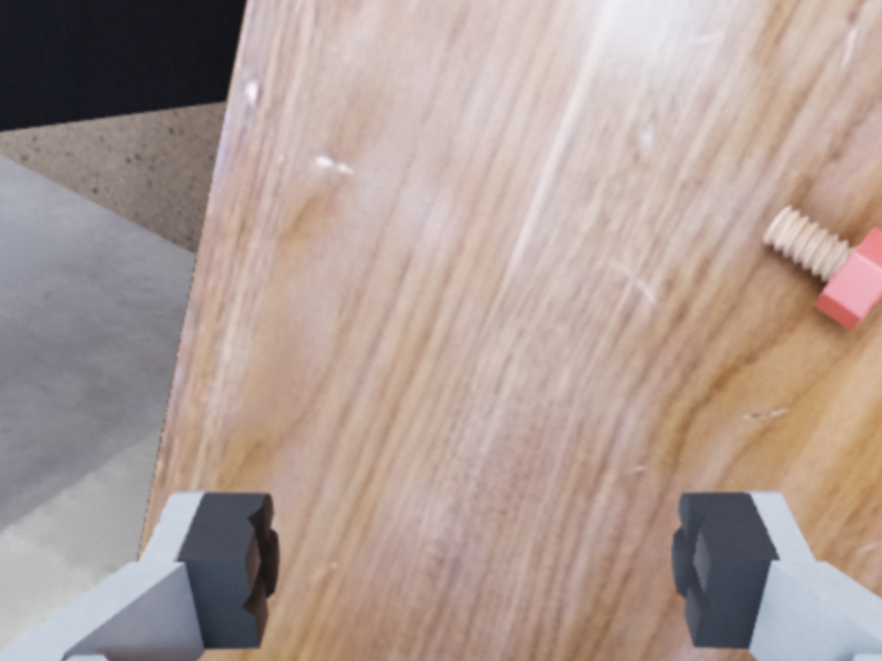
what's the in-plane offset to the surface at (441, 2) from the tool tip's line
[A] 0.8 centimetres to the left, 5.6 centimetres up
[B] 0.8 centimetres to the left, 5.6 centimetres down
=> [A] 0.8 centimetres to the left, 5.6 centimetres up
Compute the x-y correction (end-effector frame, no approach) needed to point the gripper at the red screw.
[A] 10.0 centimetres to the right, 0.0 centimetres up
[B] 10.0 centimetres to the left, 0.0 centimetres up
=> [A] 10.0 centimetres to the right, 0.0 centimetres up
The surface at (320, 227) — left of the gripper or not?
[A] No
[B] Yes
=> [B] Yes
